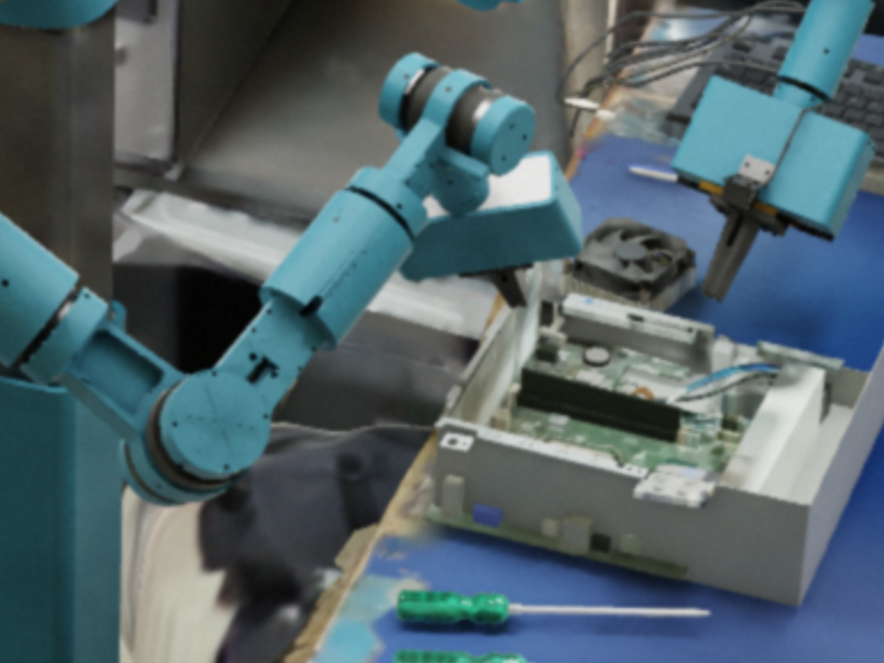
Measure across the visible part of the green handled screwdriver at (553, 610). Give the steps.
True size: about 22.8 cm
Opposite edges: (397, 605), (702, 615)
Size in pixels = sqrt((702 - 397)^2 + (615 - 605)^2) = 305 px
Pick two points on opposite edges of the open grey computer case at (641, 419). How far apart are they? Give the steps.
True size: about 31.8 cm
Opposite edges: (459, 378), (860, 469)
Size in pixels = sqrt((860 - 459)^2 + (469 - 378)^2) = 411 px
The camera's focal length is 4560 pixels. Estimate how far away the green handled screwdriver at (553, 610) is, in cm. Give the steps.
Depth = focal length * true size / size in pixels = 4560 * 22.8 / 305 = 340.9 cm
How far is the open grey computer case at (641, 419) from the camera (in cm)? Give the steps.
Depth = focal length * true size / size in pixels = 4560 * 31.8 / 411 = 352.8 cm
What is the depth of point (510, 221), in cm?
339.9
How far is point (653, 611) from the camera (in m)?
3.406
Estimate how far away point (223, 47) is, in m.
4.534
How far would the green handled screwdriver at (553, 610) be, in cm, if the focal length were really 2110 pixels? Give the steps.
Depth = focal length * true size / size in pixels = 2110 * 22.8 / 305 = 157.7 cm
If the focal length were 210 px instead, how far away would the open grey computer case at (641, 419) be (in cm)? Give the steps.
Depth = focal length * true size / size in pixels = 210 * 31.8 / 411 = 16.2 cm
